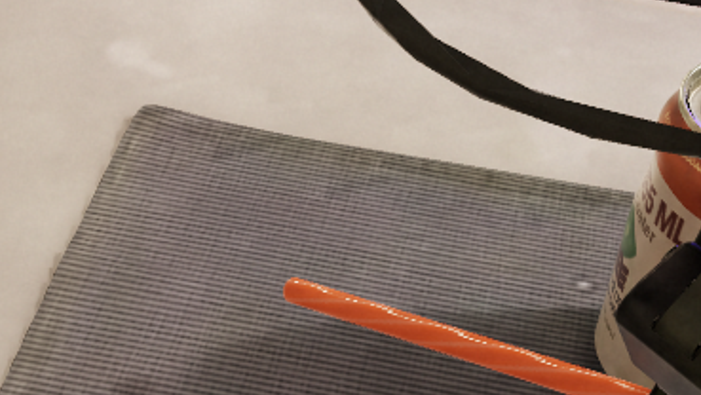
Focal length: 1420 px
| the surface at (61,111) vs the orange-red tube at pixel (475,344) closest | The orange-red tube at pixel (475,344). |
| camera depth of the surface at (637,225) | 47cm. |
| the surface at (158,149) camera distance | 59cm. |
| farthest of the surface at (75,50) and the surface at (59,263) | The surface at (75,50). |
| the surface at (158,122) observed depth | 60cm. |
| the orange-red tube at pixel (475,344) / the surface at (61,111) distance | 26cm. |
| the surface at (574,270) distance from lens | 56cm. |
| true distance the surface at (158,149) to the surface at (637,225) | 22cm. |
